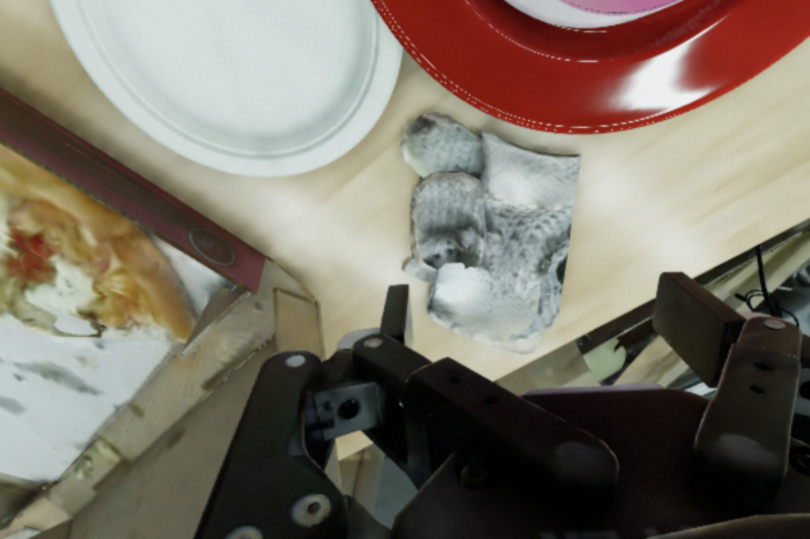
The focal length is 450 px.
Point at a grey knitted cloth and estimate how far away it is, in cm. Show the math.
Pixel: (465, 223)
Edge pixels: (409, 223), (568, 245)
Size in the image = √((568 − 409)² + (245 − 223)²) = 161 px
Actual size ≈ 11.1 cm
Depth = focal length × actual size ÷ size in the image = 450 × 11.1 ÷ 161 = 31.0 cm
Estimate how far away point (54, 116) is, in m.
0.250
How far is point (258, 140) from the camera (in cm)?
24.9
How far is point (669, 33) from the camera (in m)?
0.230
